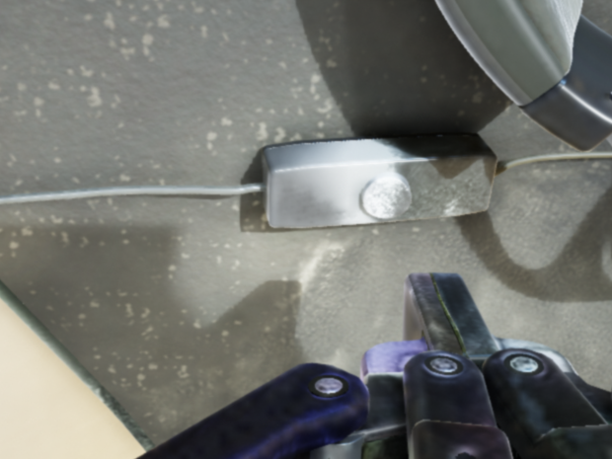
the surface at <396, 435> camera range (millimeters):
117
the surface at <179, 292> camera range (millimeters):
221
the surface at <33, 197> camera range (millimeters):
191
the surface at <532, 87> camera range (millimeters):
153
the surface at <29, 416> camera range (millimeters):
241
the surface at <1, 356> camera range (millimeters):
225
